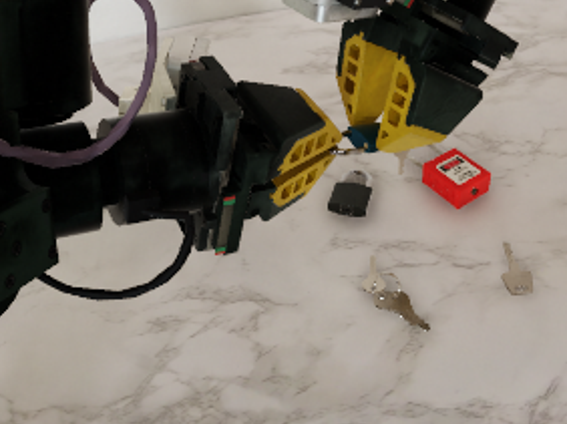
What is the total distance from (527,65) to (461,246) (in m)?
0.302

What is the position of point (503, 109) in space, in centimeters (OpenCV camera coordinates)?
(22.3, -10.3, 59.1)

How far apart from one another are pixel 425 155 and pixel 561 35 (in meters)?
0.317

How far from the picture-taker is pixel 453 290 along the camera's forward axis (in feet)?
1.428

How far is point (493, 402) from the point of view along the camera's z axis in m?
0.365

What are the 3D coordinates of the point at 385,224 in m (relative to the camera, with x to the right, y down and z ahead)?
(0.082, 0.010, 0.492)

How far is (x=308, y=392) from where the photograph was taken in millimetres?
387

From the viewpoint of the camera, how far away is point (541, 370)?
1.234 feet

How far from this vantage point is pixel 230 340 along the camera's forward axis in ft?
1.390

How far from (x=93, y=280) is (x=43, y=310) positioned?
0.157 feet

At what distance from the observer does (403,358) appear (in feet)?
1.307

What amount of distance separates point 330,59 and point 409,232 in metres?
0.288

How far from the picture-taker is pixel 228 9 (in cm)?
79.0

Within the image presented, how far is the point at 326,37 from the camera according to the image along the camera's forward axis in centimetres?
73.3
